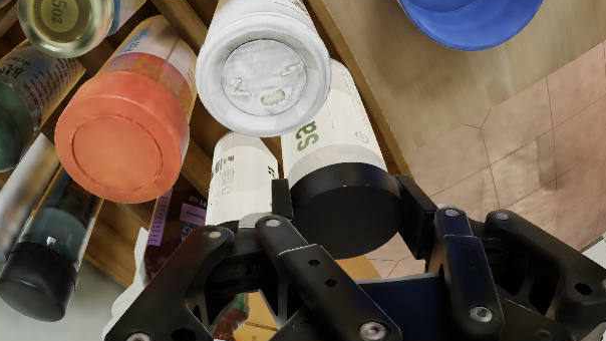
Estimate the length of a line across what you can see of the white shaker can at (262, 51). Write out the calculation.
Actual size ≈ 4.6 cm
Endpoints: (207, 33), (333, 74)
Size in pixels = √((333 - 207)² + (74 - 33)²) = 133 px
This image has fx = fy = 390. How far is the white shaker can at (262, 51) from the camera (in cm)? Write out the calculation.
Distance = focal length × actual size / size in pixels = 390 × 4.6 / 133 = 13.5 cm
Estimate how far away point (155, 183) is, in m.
0.156
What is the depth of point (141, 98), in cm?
13.8
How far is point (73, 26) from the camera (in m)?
0.152
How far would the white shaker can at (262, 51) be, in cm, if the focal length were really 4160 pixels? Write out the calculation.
Distance = focal length × actual size / size in pixels = 4160 × 4.6 / 133 = 143.9 cm
